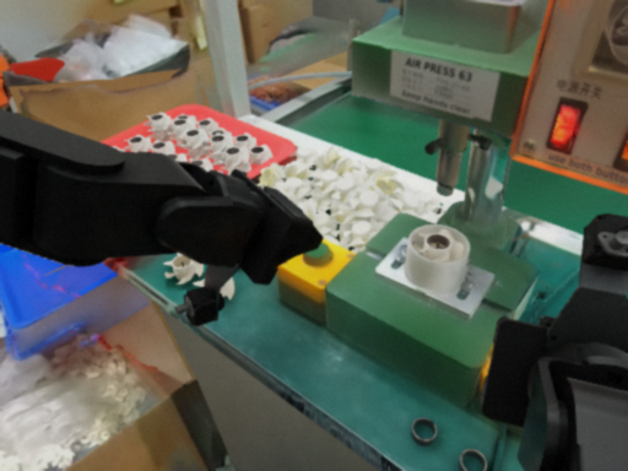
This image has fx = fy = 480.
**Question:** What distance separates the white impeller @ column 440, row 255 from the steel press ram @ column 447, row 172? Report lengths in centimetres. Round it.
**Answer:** About 9 centimeters.

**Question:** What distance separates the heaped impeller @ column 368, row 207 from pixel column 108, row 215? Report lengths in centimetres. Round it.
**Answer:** About 34 centimeters.

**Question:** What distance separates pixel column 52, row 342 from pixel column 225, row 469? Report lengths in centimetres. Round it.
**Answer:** About 48 centimeters.

